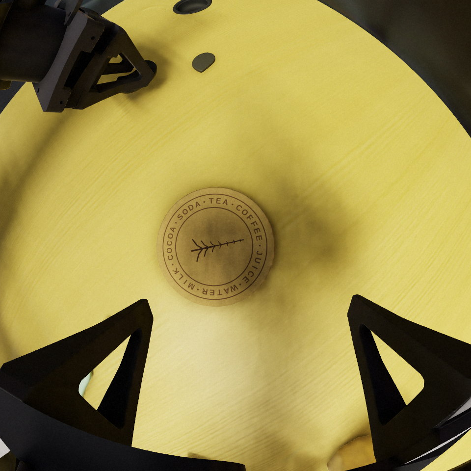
Tell me the horizontal and vertical moves to align the end effector with point 153,208.
(A) 8.3 cm left, 1.3 cm up (B) 8.3 cm right, 1.3 cm up
A
Tell me the horizontal and vertical moves to align the end effector with point 176,178.
(A) 6.3 cm left, 3.6 cm down (B) 6.3 cm right, 3.6 cm up (C) 6.3 cm right, 3.6 cm down (D) 6.3 cm left, 3.6 cm up
D
Exercise: find the lateral displacement from the fingertips to the round coaster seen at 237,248.
0.9 cm left
Does the TCP fall short of the round coaster after 5.4 cm along its heading?
(A) Yes (B) No
A
Please report the distance between the lens and point 244,305.
(A) 8.8 cm (B) 4.1 cm (C) 1.9 cm (D) 19.0 cm
D
Is the gripper going to be short of point 176,178 even after moving 20 cm in the direction it points?
(A) Yes (B) No
B
Point 153,208 — how far ahead of the fingertips along the approach axis?
(A) 2.3 cm (B) 10.6 cm (C) 6.4 cm (D) 3.8 cm
B
